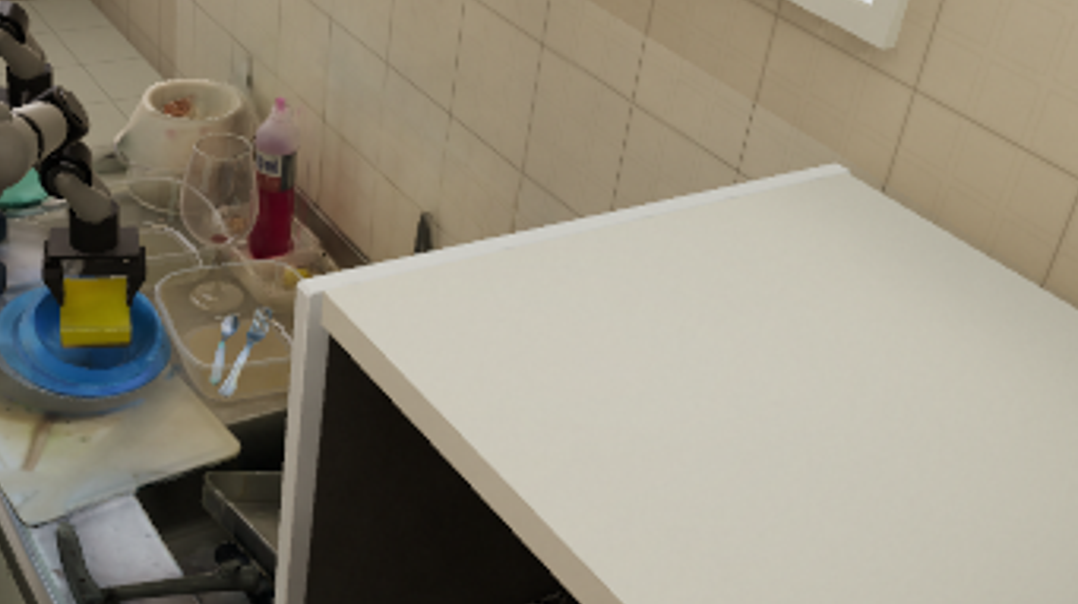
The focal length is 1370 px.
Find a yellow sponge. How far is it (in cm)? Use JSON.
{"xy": [83, 314], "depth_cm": 162.3}
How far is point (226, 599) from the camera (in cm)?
164.2
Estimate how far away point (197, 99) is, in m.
2.157
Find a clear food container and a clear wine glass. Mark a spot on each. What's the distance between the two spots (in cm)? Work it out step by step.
Clear food container: pixel (216, 298), depth ≈ 186.5 cm
Clear wine glass: pixel (219, 166), depth ≈ 177.3 cm
Gap in the image plane ≈ 17.7 cm
Depth gap = 186.5 − 177.3 = 9.2 cm
Total distance = √(gap in the image plane² + depth gap²) = √(17.7² + 9.2²) = 19.9 cm
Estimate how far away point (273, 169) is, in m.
1.907
